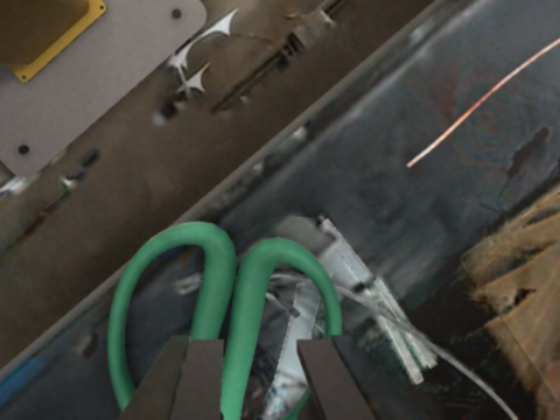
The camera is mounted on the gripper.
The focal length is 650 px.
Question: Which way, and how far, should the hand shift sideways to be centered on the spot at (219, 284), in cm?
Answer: 1.1 cm left

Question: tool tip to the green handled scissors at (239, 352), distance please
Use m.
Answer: around 0.105 m

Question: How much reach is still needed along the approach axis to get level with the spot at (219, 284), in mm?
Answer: around 99 mm

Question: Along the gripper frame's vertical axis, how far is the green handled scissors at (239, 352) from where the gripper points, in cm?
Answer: 2.1 cm down

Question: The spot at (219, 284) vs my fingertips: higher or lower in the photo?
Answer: higher

